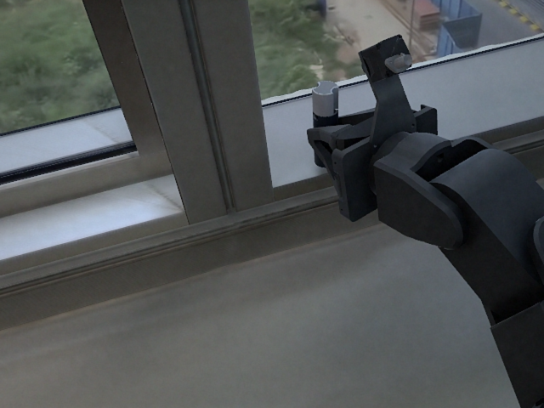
distance camera to the spot at pixel (29, 371)	65 centimeters.
Distance (the spot at pixel (201, 239), the grey notched cylinder at (326, 97))	19 centimeters.
Euclidean distance the spot at pixel (325, 254) to the spot at pixel (29, 371)	39 centimeters.
front-most of the spot at pixel (543, 296), the spot at pixel (201, 239)	The spot at pixel (543, 296).
